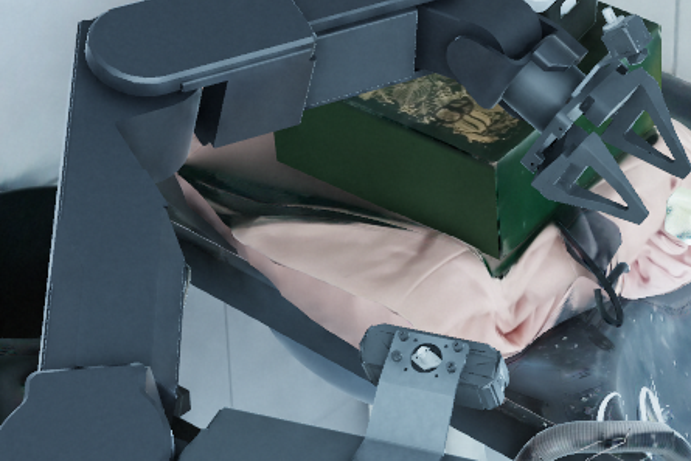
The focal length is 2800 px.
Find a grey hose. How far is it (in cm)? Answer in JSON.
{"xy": [673, 441], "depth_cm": 227.1}
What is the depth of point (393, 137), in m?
2.378
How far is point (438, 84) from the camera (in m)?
2.401
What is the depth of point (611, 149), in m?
2.462
